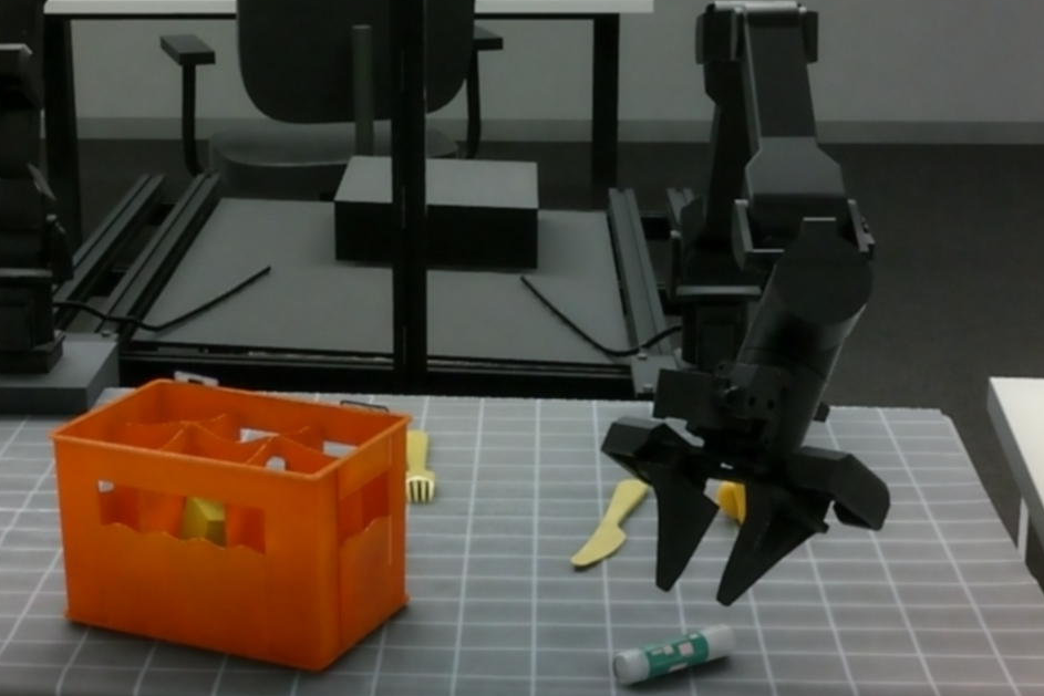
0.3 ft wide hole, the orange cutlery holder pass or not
No.
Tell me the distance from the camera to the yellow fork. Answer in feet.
5.6 ft.
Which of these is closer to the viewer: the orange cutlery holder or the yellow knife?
The orange cutlery holder.
